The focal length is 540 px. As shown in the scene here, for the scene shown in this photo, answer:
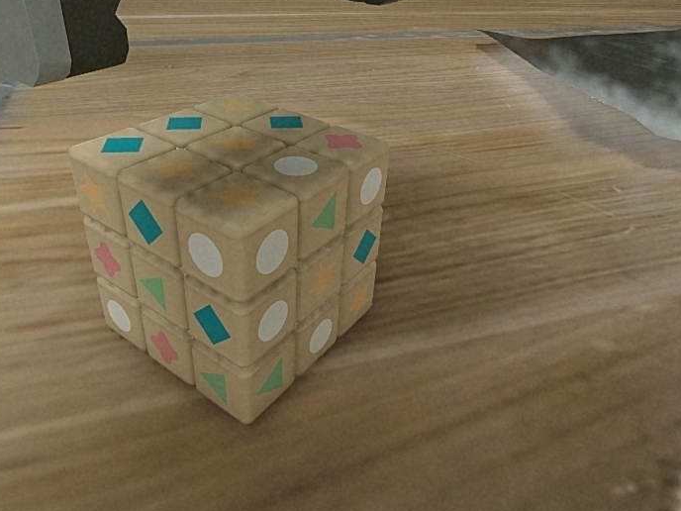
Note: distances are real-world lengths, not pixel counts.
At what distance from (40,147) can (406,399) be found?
209 mm

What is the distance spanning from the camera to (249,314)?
112 mm

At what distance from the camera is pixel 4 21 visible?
0.07 m

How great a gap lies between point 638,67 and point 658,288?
0.31 meters

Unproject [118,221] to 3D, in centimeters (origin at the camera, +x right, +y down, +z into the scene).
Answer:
(-5.1, -0.8, 12.3)

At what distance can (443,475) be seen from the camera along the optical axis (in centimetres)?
12.4

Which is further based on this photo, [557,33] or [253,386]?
[557,33]

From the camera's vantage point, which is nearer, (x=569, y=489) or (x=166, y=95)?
(x=569, y=489)

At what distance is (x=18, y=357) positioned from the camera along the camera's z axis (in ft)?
0.47

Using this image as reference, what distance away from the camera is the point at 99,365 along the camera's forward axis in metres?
0.14

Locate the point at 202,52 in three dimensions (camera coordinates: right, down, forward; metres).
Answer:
(-0.104, -0.152, 0.391)

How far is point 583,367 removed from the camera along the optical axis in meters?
0.15

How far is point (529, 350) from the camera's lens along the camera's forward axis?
6.21 inches

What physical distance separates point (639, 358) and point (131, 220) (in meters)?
0.14

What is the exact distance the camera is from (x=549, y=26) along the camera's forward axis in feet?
1.79

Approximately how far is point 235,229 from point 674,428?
0.12 m

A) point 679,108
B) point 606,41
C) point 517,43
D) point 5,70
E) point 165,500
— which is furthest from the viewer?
point 606,41

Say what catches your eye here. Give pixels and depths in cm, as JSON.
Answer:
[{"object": "wooden cube toy", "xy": [264, 284], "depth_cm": 11.2}]
